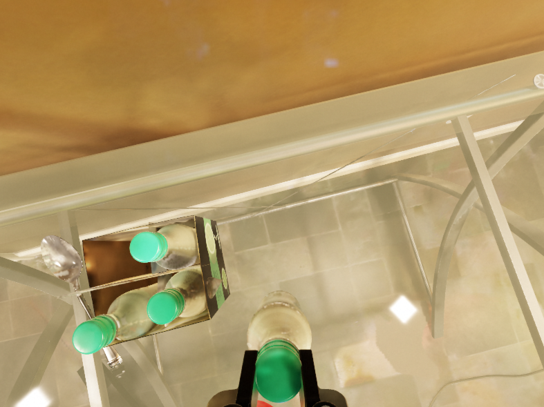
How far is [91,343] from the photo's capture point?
0.667 ft

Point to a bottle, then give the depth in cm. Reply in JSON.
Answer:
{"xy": [288, 321], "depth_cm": 18.2}

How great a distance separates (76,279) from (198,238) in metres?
0.218

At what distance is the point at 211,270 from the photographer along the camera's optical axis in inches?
11.90

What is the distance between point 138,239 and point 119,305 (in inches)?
3.47

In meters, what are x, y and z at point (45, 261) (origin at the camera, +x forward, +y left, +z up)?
(0.361, 0.306, -0.083)

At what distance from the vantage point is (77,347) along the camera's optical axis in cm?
20.3

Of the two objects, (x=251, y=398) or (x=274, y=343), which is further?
(x=274, y=343)

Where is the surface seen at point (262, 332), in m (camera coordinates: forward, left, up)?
(0.177, 0.007, -0.089)

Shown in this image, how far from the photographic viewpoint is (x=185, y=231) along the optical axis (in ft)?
0.907

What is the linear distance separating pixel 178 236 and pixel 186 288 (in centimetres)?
5.1

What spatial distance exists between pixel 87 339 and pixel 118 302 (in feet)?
0.186

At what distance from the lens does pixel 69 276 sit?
36.9cm

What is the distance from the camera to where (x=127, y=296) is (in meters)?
0.265

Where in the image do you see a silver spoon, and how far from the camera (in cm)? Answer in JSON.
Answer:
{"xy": [61, 265], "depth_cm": 37.1}

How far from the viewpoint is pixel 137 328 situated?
254mm

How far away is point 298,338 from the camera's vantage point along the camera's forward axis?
17.5cm

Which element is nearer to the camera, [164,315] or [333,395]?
[333,395]

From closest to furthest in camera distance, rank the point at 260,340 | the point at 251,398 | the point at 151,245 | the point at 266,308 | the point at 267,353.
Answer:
the point at 251,398 → the point at 267,353 → the point at 260,340 → the point at 266,308 → the point at 151,245
